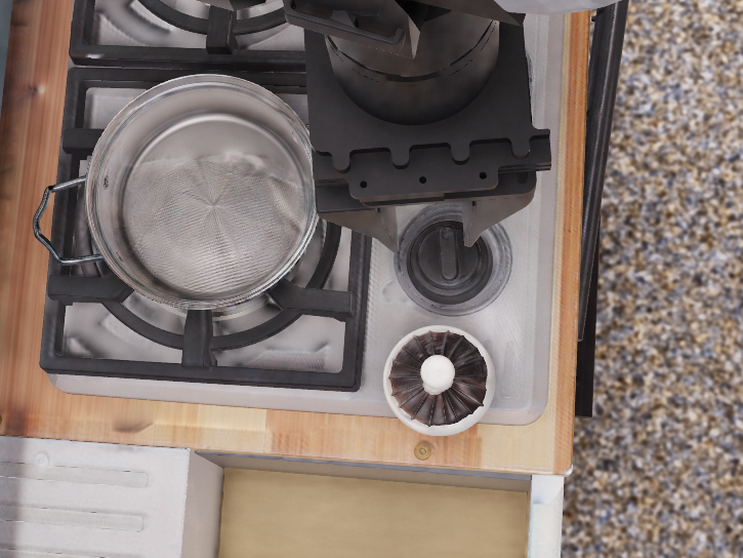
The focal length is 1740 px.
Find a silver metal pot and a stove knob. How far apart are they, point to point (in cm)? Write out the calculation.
Silver metal pot: at (209, 199), depth ≈ 73.5 cm
Stove knob: at (431, 254), depth ≈ 72.2 cm
Offset across the image ≈ 9.5 cm
Depth offset = 73.5 − 72.2 = 1.3 cm
Distance = √(offset across the image² + depth offset²) = √(9.5² + 1.3²) = 9.6 cm
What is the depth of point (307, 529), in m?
0.825
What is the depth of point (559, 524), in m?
0.731
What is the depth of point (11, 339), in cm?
77.0
